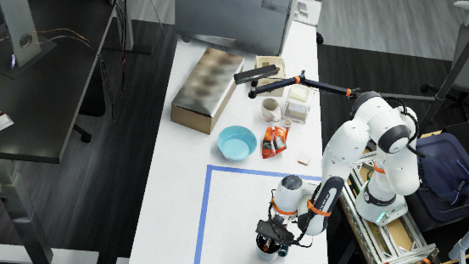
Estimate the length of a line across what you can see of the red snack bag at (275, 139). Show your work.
Physical span ≈ 13.7 cm
Edges: (273, 156), (277, 126)
Apparent span = √((277 − 273)² + (156 − 126)²) = 30 px
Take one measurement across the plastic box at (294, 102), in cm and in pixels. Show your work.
Physical span ≈ 12.2 cm
Edges: (286, 100), (310, 107)
Apparent span = √((310 − 286)² + (107 − 100)²) = 25 px
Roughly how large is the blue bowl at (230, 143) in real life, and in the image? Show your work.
Physical span ≈ 16.6 cm
Edges: (223, 129), (249, 155)
Apparent span = √((249 − 223)² + (155 − 129)²) = 37 px
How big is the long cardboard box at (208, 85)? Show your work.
Physical span ≈ 42.3 cm
Edges: (186, 126), (227, 52)
Apparent span = √((227 − 186)² + (126 − 52)²) = 85 px
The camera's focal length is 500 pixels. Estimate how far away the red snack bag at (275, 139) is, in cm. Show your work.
Distance = focal length × physical span / apparent span = 500 × 13.7 / 30 = 228.3 cm
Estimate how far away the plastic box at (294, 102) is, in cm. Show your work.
Distance = focal length × physical span / apparent span = 500 × 12.2 / 25 = 244.0 cm
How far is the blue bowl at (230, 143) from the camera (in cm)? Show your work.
Distance = focal length × physical span / apparent span = 500 × 16.6 / 37 = 224.3 cm
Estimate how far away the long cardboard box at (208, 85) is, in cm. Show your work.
Distance = focal length × physical span / apparent span = 500 × 42.3 / 85 = 248.8 cm
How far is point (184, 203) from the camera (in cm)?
204.0
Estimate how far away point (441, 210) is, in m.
1.948
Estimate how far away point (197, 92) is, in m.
2.258
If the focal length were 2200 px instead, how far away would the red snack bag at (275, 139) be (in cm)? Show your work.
Distance = focal length × physical span / apparent span = 2200 × 13.7 / 30 = 1004.7 cm
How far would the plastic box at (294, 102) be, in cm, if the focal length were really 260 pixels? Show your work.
Distance = focal length × physical span / apparent span = 260 × 12.2 / 25 = 126.9 cm
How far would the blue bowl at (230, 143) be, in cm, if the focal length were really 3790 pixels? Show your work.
Distance = focal length × physical span / apparent span = 3790 × 16.6 / 37 = 1700.4 cm
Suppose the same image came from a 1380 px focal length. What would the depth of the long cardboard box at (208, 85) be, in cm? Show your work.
Distance = focal length × physical span / apparent span = 1380 × 42.3 / 85 = 686.8 cm
